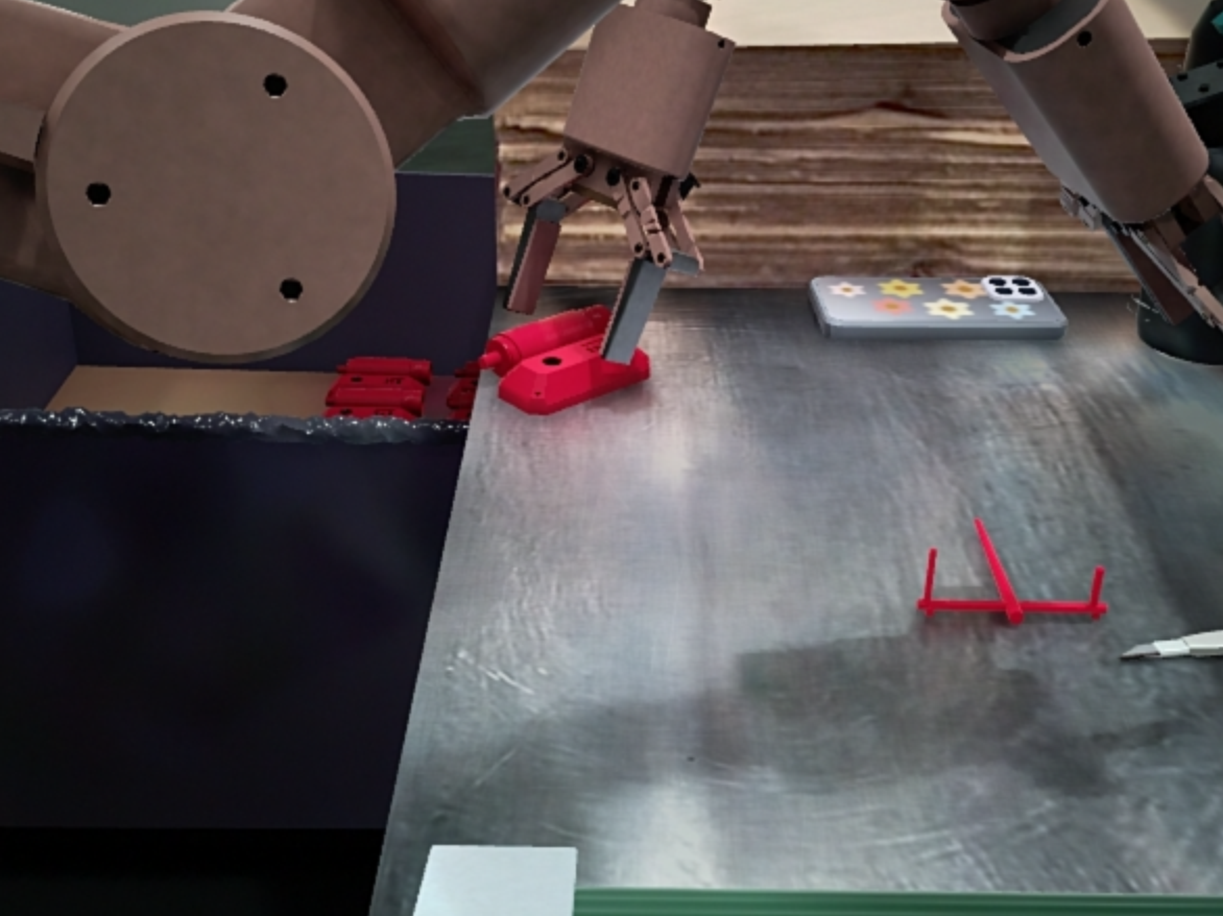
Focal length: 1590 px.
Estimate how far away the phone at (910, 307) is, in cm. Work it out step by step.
True span ≈ 16.1 cm
Endpoints: (813, 307), (1058, 307)
Span in pixels = 1058 - 813 = 245 px
Depth = focal length × true span / span in pixels = 1590 × 16.1 / 245 = 104.5 cm
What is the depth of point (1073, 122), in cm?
54.1
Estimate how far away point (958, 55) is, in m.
1.007
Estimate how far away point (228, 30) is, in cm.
29.5
